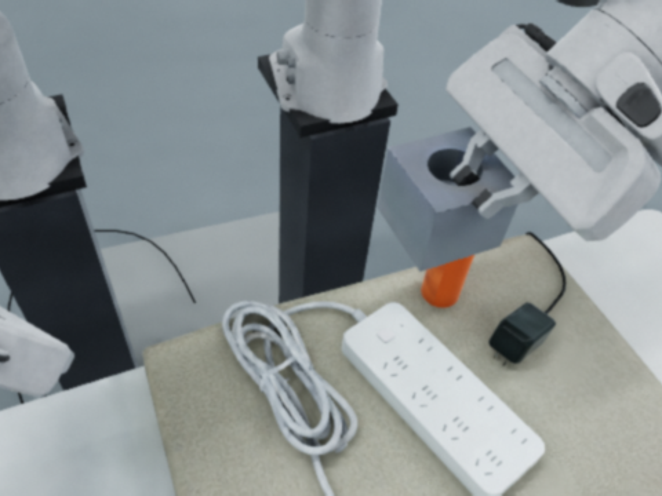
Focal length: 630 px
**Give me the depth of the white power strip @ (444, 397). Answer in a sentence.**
The distance between the lens and the white power strip @ (444, 397) is 63.8 cm.

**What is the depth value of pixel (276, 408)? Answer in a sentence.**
From the look of it, pixel (276, 408) is 61.3 cm from the camera.

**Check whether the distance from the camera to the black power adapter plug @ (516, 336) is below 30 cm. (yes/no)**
No

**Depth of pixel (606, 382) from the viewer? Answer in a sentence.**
The distance between the lens and pixel (606, 382) is 69.5 cm.

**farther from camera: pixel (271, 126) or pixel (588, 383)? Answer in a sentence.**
Comparing pixel (588, 383) and pixel (271, 126), the more distant object is pixel (271, 126).

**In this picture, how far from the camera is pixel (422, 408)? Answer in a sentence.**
The distance from the camera to pixel (422, 408) comes out to 62.9 cm.

